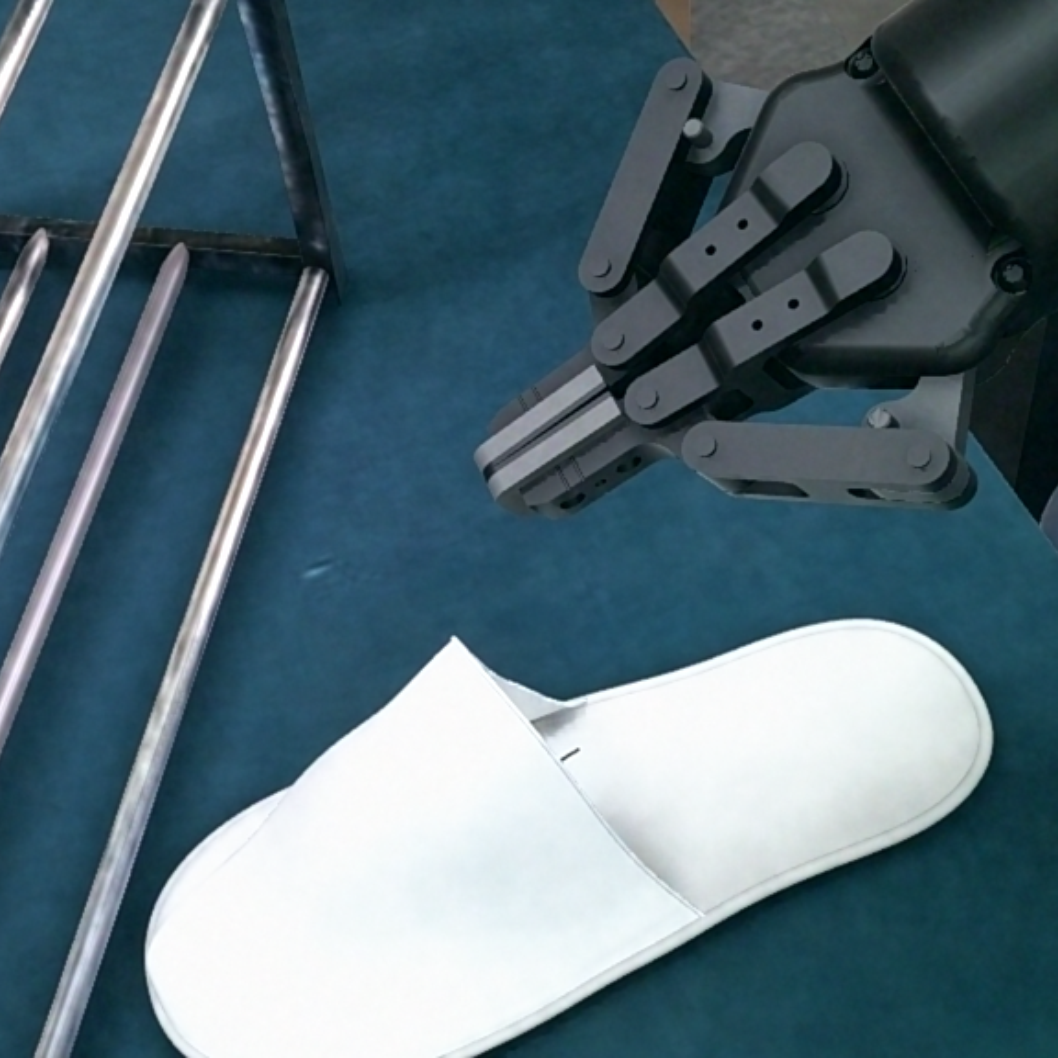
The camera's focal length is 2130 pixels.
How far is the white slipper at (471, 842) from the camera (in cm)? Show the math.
True size ≈ 27.0 cm
Endpoints: (152, 1004), (901, 626)
Size in pixels = √((901 - 152)² + (1004 - 626)²) = 839 px
Distance = focal length × true size / size in pixels = 2130 × 27.0 / 839 = 68.5 cm
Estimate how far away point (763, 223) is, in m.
0.478
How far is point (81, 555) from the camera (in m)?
0.778
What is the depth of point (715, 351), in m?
0.479
